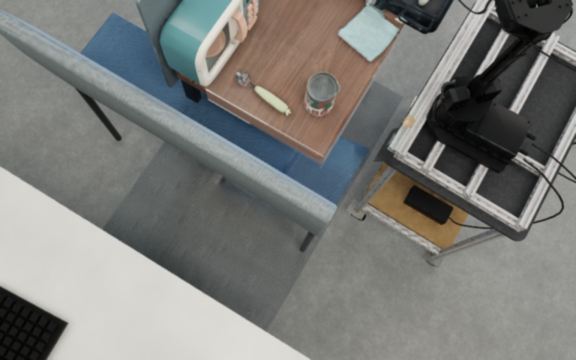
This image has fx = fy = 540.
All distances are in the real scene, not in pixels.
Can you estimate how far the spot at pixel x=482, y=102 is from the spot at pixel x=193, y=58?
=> 586mm
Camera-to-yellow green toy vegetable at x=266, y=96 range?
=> 1177mm
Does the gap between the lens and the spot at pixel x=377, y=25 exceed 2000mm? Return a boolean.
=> false
